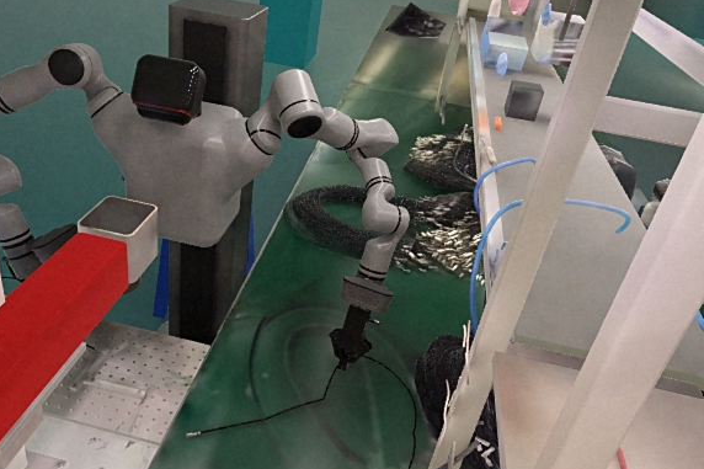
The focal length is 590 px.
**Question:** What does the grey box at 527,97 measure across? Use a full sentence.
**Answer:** Side to side, the width of the grey box at 527,97 is about 0.08 m.

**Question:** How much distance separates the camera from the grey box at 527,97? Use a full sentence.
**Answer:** The distance from the camera to the grey box at 527,97 is 1.44 m.

